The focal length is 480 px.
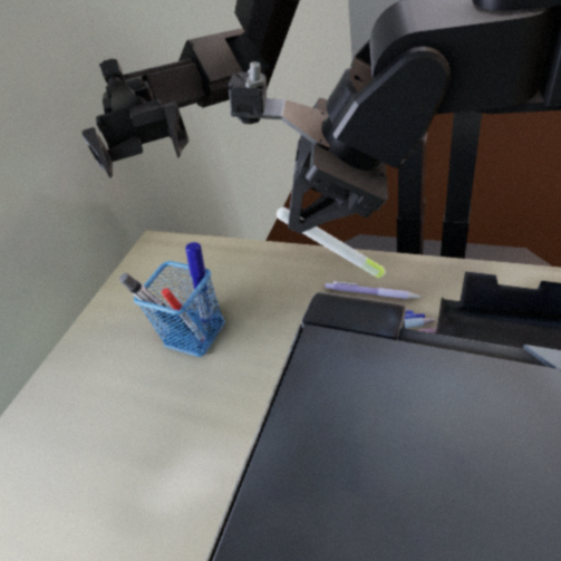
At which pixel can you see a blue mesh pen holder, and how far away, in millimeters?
(218, 321), 675 millimeters

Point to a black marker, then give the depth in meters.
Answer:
[143, 293], 0.586 meters

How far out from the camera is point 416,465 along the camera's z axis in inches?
12.63

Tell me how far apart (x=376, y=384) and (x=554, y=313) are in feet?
0.988

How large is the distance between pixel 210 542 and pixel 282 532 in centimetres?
21.0

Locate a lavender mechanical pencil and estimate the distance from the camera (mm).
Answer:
(345, 288), 673 mm

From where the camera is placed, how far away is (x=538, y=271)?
64.4cm

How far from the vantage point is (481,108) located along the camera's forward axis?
0.317m

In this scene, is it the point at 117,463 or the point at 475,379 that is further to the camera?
the point at 117,463

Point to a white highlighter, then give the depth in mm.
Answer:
(331,241), 459 mm

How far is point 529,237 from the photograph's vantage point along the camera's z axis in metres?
1.718

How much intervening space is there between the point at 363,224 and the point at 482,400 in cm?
162.1

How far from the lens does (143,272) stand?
2.575 ft

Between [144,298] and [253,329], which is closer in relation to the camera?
[144,298]

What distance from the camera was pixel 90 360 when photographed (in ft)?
2.198

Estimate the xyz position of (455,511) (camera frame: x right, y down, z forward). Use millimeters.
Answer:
(109, 143, 297)

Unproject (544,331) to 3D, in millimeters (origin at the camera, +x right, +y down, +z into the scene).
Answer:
(303, 59, 542)

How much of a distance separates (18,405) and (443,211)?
166.9 cm

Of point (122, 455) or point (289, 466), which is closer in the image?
point (289, 466)

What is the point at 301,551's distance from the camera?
0.295 meters

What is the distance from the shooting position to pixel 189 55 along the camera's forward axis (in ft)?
2.919
